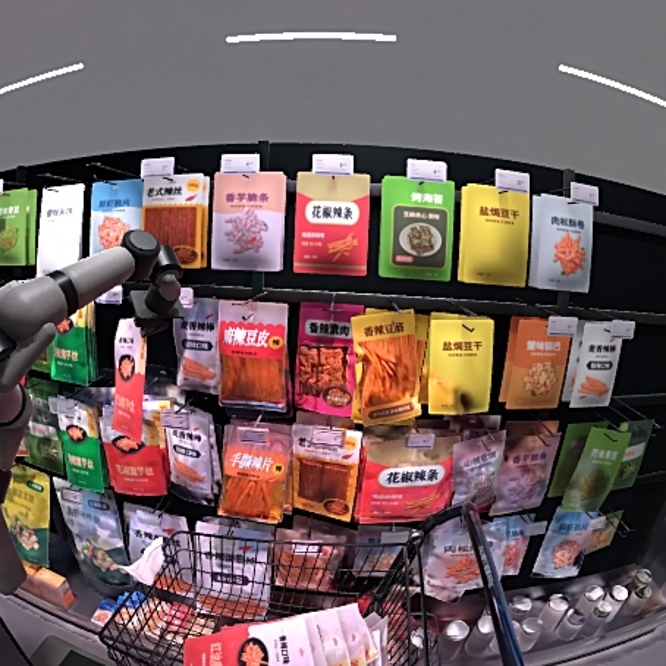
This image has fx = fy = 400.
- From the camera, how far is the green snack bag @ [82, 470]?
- 97.8 centimeters
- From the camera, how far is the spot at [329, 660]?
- 56.4 centimeters
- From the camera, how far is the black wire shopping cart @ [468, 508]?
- 72.4 centimeters
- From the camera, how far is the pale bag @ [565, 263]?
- 86.4 centimeters
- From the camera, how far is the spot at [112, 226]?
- 91.2 centimeters
